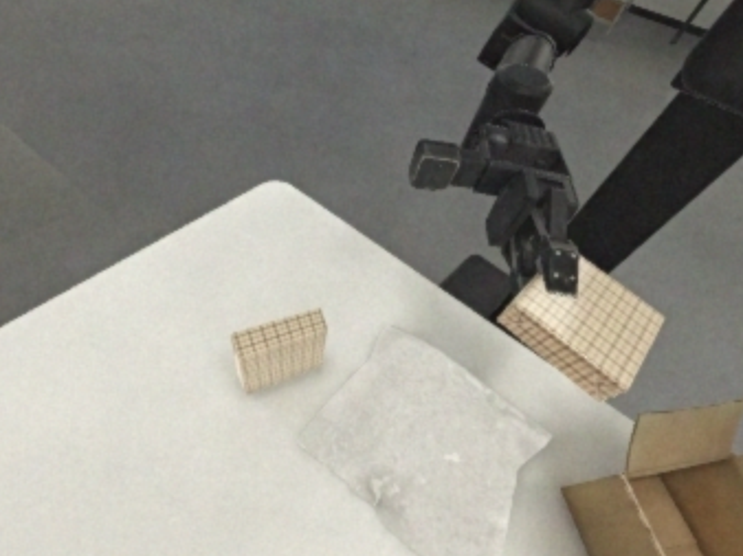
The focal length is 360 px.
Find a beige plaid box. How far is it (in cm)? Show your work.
Location: (295, 348)
Edge pixels: (237, 364), (324, 339)
Span in the image = sqrt((324 - 237)^2 + (364 - 339)^2) = 91 px
Real span ≈ 9.9 cm
Depth = focal length * real span / span in the image = 360 * 9.9 / 91 = 39.2 cm
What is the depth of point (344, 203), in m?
1.924
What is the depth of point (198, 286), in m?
0.541
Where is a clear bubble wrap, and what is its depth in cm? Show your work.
Location: (440, 493)
Edge pixels: (391, 531), (496, 391)
Span in the image = sqrt((496 - 391)^2 + (531 - 391)^2) = 175 px
Real span ≈ 21.4 cm
Depth = focal length * real span / span in the image = 360 * 21.4 / 175 = 44.0 cm
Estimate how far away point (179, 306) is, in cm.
51.6
